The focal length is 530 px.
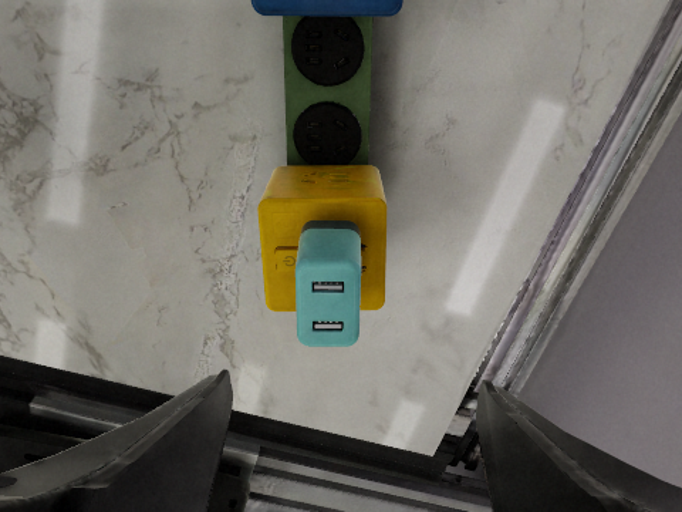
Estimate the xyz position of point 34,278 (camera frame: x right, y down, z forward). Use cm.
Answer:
(-20.3, 1.5, 36.0)

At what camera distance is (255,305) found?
0.37m

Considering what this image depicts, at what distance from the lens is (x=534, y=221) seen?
34.2cm

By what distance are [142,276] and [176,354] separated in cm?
6.5

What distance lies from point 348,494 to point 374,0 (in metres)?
0.38

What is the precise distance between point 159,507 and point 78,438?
13.81 inches

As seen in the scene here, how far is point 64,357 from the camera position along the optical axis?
15.24 inches

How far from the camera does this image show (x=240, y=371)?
0.39 metres

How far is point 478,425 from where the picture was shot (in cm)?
14.7

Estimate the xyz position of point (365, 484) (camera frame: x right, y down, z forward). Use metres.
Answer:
(0.021, 0.189, 0.438)

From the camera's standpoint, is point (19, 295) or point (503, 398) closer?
point (503, 398)

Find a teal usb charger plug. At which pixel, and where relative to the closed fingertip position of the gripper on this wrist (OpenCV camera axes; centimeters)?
[318,269], offset (-1.2, -2.7, 6.3)

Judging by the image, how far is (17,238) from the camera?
1.144 ft

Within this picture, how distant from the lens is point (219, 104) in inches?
12.32

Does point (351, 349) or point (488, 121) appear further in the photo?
point (351, 349)

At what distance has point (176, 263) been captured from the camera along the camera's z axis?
356mm

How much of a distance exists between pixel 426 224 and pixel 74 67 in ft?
0.74

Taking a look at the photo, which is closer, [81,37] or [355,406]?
[81,37]
